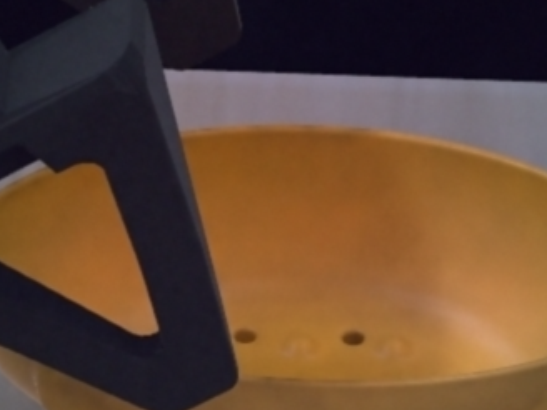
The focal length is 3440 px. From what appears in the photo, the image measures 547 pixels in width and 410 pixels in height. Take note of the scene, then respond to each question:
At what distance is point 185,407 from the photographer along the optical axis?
1.808 ft

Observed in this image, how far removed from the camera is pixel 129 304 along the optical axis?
2.117 ft

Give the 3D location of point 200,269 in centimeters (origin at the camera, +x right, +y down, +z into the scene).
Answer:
(-1.1, 1.0, 53.0)

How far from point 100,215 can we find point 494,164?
0.074m

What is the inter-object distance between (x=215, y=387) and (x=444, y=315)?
0.354ft

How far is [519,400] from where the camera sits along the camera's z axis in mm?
595

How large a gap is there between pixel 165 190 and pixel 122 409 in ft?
0.304

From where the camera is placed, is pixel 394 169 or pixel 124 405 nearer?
pixel 124 405

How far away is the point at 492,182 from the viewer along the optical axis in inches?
25.23

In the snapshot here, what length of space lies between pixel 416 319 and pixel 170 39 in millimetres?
71

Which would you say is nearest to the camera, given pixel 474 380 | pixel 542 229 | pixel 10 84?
pixel 10 84

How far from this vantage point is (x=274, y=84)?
29.60 inches

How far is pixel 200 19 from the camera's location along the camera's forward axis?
0.630 m

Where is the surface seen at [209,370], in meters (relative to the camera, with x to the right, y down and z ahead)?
(-0.010, 0.026, 0.546)

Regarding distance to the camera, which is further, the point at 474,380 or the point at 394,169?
the point at 394,169

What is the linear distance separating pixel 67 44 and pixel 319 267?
15.9 centimetres

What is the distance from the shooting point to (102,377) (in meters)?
0.544

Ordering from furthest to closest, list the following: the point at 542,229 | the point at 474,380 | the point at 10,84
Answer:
the point at 542,229 → the point at 474,380 → the point at 10,84

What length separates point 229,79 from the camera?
753 millimetres

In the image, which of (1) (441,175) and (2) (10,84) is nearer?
(2) (10,84)

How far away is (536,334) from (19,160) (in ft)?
0.520

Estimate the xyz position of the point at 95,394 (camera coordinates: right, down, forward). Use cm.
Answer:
(-3.1, 3.3, 59.6)

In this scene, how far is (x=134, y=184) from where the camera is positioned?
51.0 centimetres
